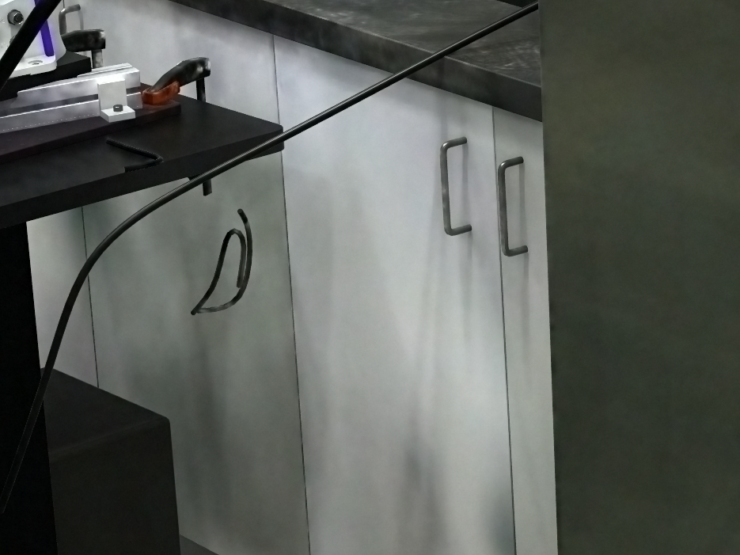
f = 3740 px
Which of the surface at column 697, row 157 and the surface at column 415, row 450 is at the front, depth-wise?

the surface at column 697, row 157

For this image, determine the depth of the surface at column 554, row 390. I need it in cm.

Estimated at 351 centimetres.

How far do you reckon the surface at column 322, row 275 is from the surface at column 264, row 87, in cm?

Around 23 centimetres.

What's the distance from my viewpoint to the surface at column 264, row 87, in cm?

About 437 centimetres.

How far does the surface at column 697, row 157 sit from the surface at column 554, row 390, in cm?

Around 35 centimetres, point to point.

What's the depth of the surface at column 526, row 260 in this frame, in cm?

About 402 centimetres from the camera.

